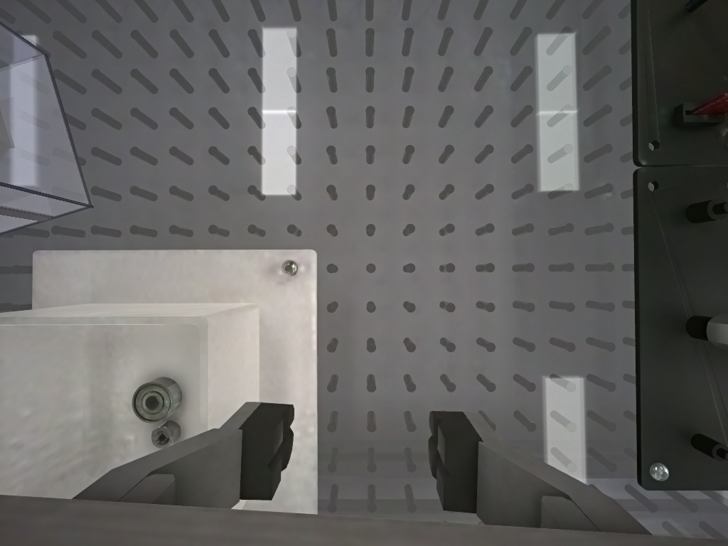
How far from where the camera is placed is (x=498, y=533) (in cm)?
3.2

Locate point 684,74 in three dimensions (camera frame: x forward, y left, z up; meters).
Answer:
(0.158, -0.198, 0.123)

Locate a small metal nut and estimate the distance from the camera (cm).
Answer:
[167,427], 15.0 cm

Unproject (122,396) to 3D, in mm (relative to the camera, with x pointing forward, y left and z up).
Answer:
(156, 147, -75)

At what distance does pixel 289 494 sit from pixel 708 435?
259 mm

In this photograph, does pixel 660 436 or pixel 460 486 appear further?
pixel 660 436

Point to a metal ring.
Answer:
[148, 395]

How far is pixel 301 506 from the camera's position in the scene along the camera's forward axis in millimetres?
156

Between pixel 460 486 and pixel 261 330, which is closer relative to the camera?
pixel 460 486

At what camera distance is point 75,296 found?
6.23 inches

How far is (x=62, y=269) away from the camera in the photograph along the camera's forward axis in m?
0.16

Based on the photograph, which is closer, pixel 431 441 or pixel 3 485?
pixel 431 441

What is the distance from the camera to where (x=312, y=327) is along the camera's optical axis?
0.16m

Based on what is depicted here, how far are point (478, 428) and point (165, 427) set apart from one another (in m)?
0.17

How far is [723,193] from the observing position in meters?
0.16

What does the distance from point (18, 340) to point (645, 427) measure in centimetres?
34.8

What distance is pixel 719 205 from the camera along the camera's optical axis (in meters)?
0.14

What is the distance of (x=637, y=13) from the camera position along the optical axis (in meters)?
0.16

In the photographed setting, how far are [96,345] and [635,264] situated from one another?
1.100ft
